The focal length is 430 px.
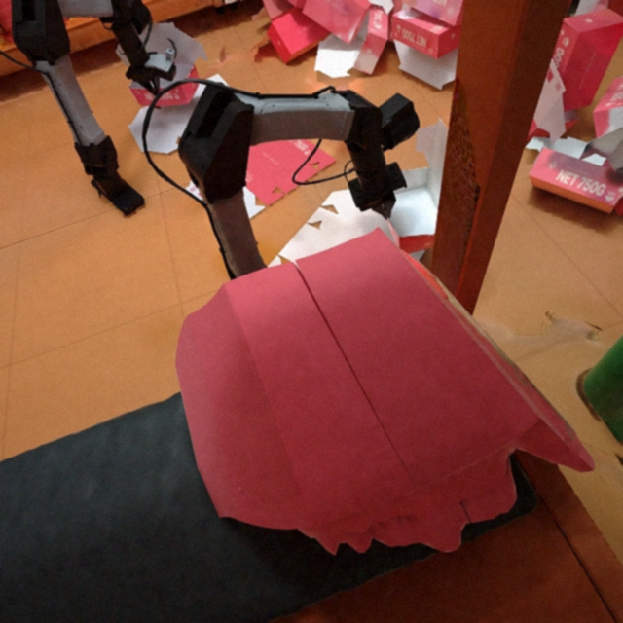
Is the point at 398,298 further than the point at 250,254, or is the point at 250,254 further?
the point at 250,254

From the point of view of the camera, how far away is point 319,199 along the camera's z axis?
1.088 metres

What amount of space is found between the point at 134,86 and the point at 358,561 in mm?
1417

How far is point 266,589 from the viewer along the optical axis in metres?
0.522

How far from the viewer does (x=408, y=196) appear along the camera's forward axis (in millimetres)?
968

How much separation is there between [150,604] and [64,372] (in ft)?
1.859

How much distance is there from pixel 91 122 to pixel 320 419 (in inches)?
40.20

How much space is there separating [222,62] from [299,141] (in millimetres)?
583

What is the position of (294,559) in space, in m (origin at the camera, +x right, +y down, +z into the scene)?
(-0.021, 0.307, 0.532)

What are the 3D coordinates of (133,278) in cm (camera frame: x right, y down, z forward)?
(-43.0, -7.9, 104.1)

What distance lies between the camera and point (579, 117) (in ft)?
3.605

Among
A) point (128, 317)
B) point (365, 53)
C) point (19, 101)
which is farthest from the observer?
point (19, 101)

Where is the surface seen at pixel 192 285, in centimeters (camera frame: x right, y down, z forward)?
(-27.8, -6.0, 100.1)

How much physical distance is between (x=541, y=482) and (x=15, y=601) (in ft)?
2.288

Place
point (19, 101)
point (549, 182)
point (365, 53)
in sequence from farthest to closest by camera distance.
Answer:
1. point (19, 101)
2. point (365, 53)
3. point (549, 182)

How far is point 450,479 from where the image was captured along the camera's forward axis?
41.9 centimetres

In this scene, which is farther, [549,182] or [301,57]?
[301,57]

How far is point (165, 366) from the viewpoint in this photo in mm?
896

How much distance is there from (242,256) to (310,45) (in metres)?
1.057

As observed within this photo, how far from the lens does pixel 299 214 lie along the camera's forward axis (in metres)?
1.070

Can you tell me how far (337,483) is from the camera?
0.399 m

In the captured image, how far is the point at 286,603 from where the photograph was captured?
513mm

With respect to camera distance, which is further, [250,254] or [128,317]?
[128,317]
